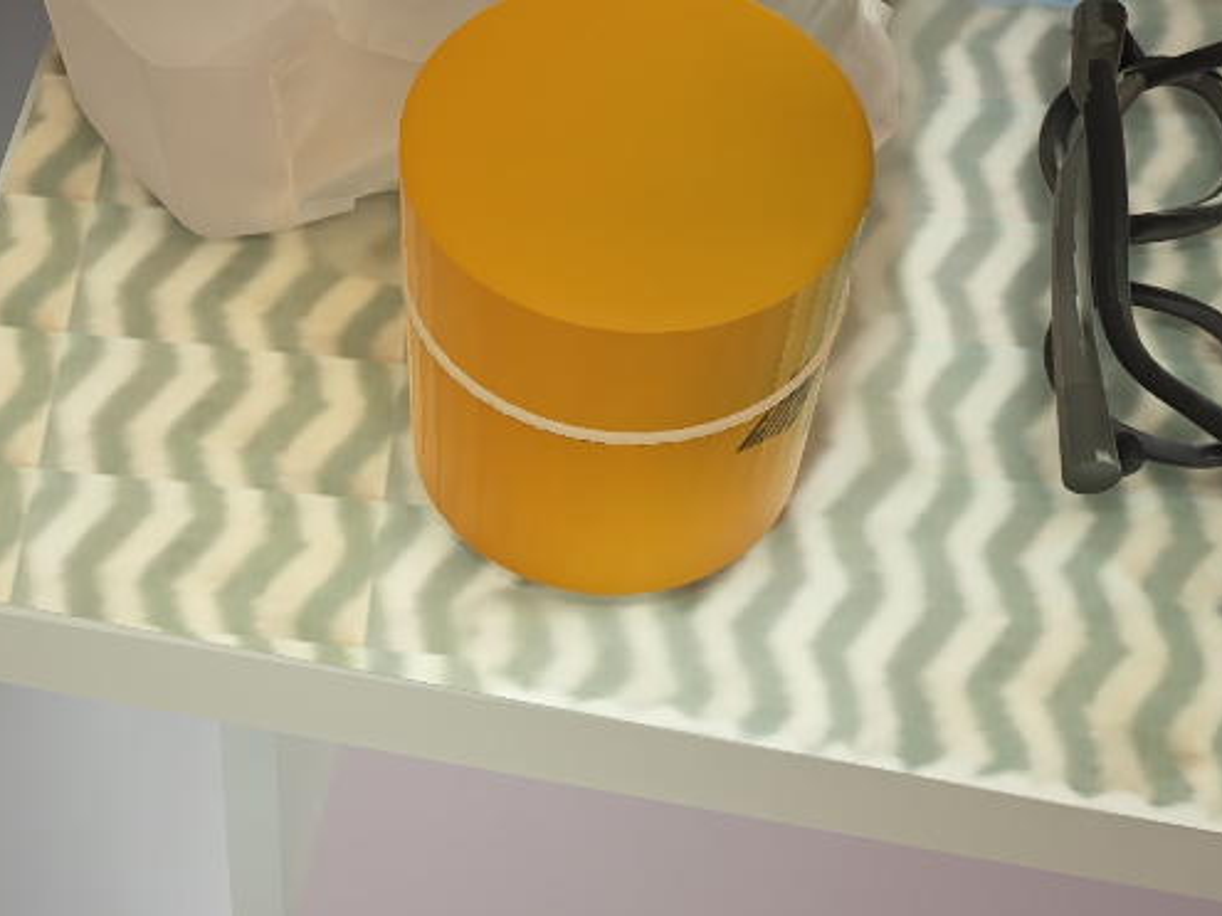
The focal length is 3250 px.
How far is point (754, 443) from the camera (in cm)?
70.2
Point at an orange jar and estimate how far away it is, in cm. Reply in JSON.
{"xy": [569, 541], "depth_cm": 72.2}
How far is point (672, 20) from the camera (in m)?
0.696
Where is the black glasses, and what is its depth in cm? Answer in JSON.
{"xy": [1097, 198], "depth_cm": 77.4}
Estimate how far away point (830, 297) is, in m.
0.678
